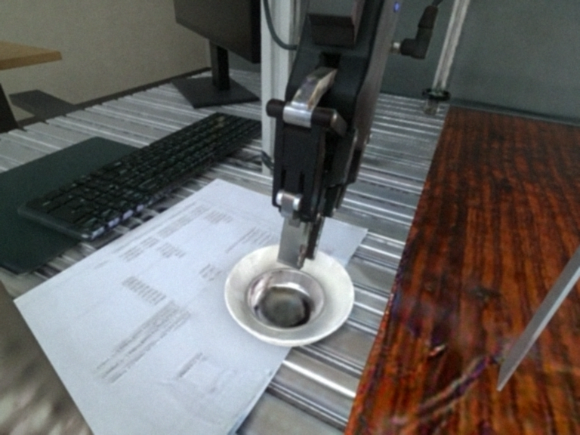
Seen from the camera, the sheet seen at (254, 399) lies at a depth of 23.0 centimetres.
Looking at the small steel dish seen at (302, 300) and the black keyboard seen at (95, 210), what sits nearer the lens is the small steel dish.
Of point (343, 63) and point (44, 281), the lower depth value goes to point (343, 63).
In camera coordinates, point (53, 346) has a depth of 25.5 centimetres.
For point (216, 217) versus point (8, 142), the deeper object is point (8, 142).
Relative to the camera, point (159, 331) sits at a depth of 27.0 centimetres.
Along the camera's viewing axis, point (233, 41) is 60.1 centimetres out.
